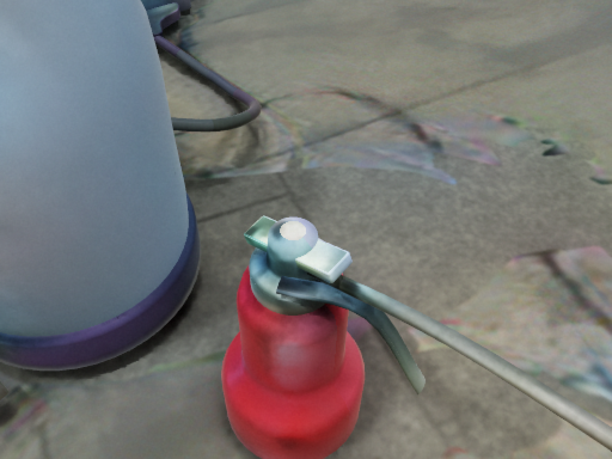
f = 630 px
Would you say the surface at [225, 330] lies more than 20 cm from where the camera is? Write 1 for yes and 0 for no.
1

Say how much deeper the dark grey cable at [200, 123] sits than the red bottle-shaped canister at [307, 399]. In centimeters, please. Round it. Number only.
13

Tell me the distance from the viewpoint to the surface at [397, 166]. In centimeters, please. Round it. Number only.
48

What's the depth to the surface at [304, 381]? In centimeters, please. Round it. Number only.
28

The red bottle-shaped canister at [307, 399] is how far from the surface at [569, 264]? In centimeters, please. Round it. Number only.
22

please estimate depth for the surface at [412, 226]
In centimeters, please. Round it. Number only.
44

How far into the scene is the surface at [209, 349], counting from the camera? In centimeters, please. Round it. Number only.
37

